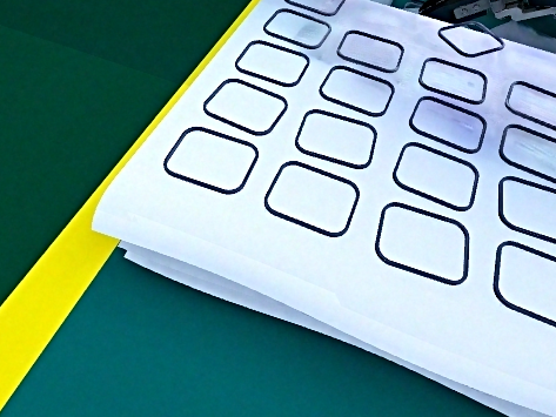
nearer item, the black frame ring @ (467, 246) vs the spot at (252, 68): The black frame ring @ (467, 246).
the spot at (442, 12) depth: 15 inches.
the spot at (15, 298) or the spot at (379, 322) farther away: The spot at (15, 298).
